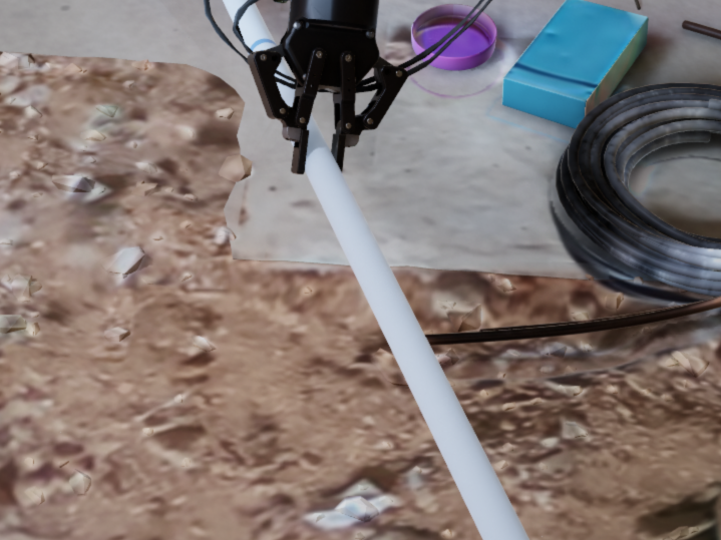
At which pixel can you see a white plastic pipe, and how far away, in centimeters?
[456, 451], 181.3 centimeters

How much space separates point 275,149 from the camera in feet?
8.453

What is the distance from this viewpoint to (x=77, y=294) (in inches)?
95.35

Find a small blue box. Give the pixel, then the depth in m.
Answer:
[572, 65], 2.623 m

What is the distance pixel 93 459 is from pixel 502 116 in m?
0.599

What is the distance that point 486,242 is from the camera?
2.472 metres

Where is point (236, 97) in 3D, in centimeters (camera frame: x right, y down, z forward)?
(-12.2, -17.0, 264.0)

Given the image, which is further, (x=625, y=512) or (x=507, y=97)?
(x=507, y=97)

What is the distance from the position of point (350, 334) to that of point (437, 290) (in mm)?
92

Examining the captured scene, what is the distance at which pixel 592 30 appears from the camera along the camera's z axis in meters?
2.669

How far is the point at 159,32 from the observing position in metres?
2.722

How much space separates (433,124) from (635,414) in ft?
1.440

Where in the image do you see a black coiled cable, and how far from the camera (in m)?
(619, 129), 2.560 m

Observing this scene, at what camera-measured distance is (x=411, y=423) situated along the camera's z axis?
7.574 feet

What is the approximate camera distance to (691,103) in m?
2.576

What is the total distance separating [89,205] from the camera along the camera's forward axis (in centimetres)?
249.7

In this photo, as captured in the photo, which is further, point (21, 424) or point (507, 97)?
point (507, 97)

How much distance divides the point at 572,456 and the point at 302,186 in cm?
43.8

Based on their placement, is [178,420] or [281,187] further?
[281,187]

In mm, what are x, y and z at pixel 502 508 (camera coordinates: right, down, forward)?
(93, 155, 1742)
